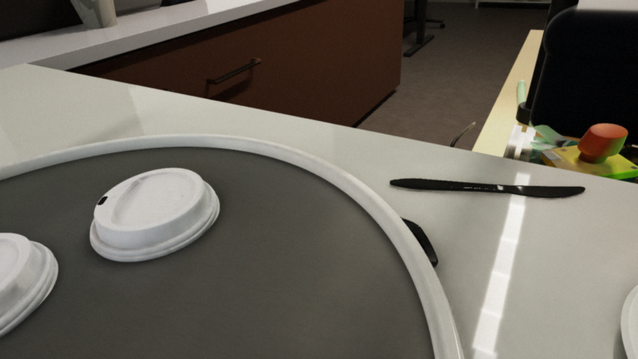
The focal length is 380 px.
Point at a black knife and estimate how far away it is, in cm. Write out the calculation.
Pixel: (423, 185)
Edges: (389, 183), (581, 193)
Apparent span = √((581 − 389)² + (193 − 183)²) = 192 px
Real span ≈ 15.7 cm
Depth = focal length × real span / apparent span = 380 × 15.7 / 192 = 31.1 cm
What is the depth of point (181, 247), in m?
0.257
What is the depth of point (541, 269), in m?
0.253
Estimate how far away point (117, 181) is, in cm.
33.5
